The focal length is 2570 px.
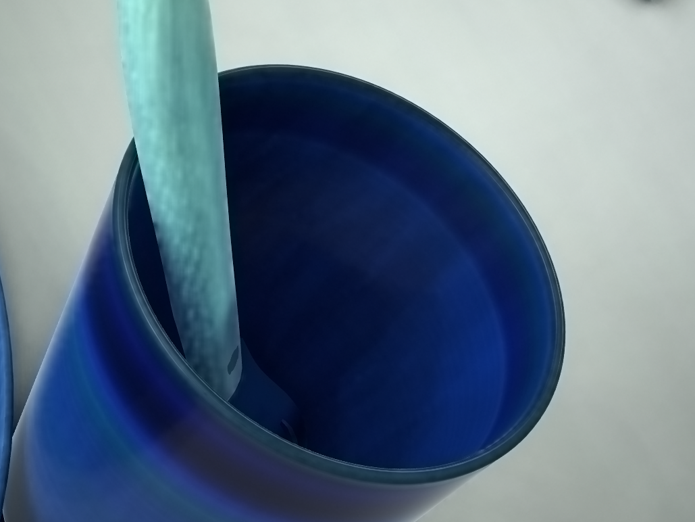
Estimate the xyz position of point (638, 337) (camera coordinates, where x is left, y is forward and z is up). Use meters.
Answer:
(-0.060, 0.527, -0.016)

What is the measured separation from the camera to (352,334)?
17.46 inches

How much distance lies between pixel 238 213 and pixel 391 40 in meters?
0.12

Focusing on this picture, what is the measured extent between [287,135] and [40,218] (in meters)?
0.08

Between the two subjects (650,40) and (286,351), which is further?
(650,40)

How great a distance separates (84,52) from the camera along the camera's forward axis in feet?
1.66

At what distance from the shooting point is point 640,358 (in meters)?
0.52

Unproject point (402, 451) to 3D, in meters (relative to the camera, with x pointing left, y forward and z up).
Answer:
(-0.009, 0.433, -0.032)

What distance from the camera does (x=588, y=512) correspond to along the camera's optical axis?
0.49m

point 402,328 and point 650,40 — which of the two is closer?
point 402,328

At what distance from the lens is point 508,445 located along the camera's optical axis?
1.259ft

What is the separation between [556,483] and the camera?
1.626 feet

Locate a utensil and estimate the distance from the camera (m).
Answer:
(184, 196), 0.380 m

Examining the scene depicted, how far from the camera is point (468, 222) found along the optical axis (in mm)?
419

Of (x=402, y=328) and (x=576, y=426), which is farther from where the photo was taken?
(x=576, y=426)

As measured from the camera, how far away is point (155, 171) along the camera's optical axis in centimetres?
37.5

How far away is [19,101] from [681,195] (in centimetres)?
15.0

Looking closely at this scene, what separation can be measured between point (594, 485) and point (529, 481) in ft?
0.05
